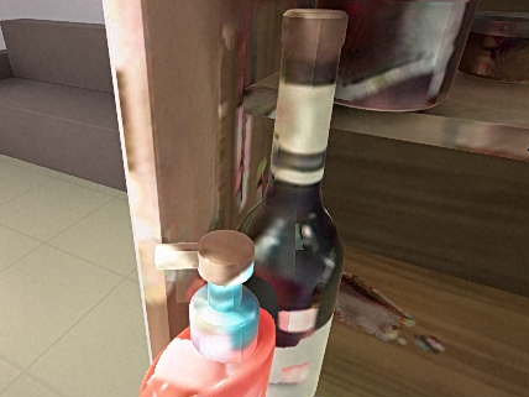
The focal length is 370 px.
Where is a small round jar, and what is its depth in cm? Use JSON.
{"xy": [528, 59], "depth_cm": 22.5}
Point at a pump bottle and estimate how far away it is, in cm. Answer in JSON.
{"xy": [187, 381], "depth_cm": 14.8}
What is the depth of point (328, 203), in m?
0.498
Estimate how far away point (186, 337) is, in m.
0.166
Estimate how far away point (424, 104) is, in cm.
17.9
